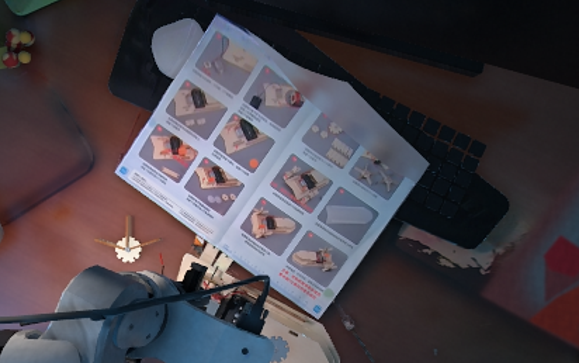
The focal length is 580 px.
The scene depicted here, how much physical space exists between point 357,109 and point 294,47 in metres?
0.11

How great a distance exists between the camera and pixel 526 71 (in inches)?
22.90

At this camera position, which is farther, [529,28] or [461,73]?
[461,73]

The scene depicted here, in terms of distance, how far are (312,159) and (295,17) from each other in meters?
0.16

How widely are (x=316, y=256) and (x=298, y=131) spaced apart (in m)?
0.14

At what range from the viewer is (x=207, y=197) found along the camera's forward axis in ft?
2.12

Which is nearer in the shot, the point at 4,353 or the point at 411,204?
the point at 4,353

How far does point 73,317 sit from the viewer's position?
0.37 m

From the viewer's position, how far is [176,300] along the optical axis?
14.23 inches

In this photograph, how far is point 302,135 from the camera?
0.63 meters

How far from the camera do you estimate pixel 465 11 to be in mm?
483

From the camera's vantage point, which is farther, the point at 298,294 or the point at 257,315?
the point at 298,294

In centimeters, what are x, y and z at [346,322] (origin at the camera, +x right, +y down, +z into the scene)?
(6.3, 15.7, 64.7)

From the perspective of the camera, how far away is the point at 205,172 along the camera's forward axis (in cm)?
64.3

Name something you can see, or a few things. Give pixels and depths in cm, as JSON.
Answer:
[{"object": "computer mouse", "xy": [169, 56], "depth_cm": 62.8}, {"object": "partly assembled paddle wheel", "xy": [127, 245], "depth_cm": 63.9}, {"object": "instruction sheet", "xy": [293, 217], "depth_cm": 64.0}]

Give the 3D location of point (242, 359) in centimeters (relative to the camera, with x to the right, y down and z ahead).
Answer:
(-3.7, 13.9, 45.2)

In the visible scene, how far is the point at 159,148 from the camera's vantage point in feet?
2.11

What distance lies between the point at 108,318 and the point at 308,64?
1.245 ft
